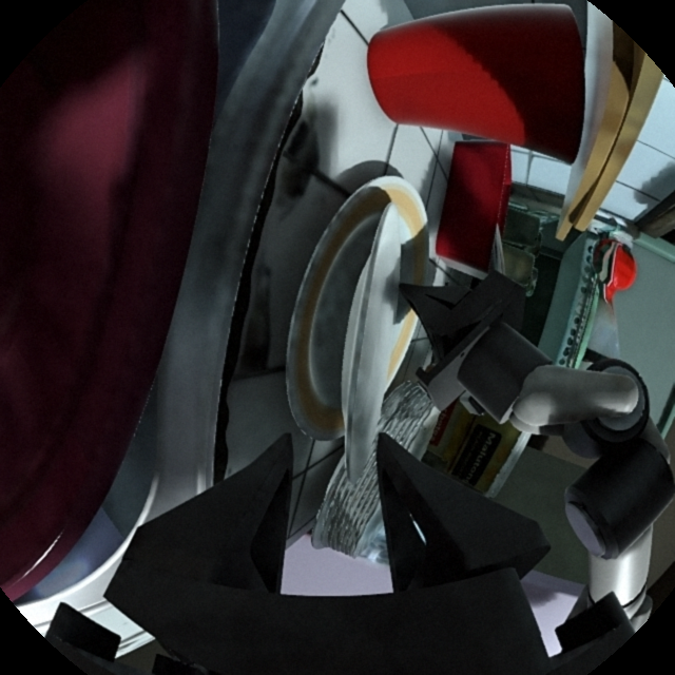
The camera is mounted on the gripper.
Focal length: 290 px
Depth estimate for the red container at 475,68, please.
3.5 in
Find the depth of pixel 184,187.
3.0 in
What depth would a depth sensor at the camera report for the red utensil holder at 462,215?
12.0 in
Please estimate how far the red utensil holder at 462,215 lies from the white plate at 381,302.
7.1 in
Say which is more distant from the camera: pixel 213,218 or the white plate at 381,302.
the white plate at 381,302
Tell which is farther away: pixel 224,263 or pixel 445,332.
pixel 445,332
